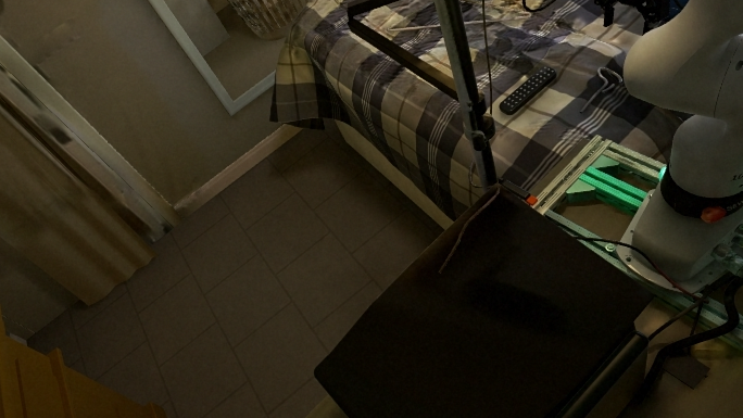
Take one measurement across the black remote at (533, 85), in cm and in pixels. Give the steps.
Real size ~ 17.4 cm
Endpoints: (502, 112), (553, 68)
Size in pixels = sqrt((553 - 502)**2 + (112 - 68)**2) = 67 px
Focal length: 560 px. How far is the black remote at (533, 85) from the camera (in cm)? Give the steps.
Distance = focal length * real size / size in pixels = 560 * 17.4 / 67 = 145.4 cm
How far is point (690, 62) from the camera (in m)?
0.692
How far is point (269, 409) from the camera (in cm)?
196.3
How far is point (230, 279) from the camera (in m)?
2.393
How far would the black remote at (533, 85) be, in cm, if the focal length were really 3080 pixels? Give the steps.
Distance = focal length * real size / size in pixels = 3080 * 17.4 / 67 = 799.9 cm
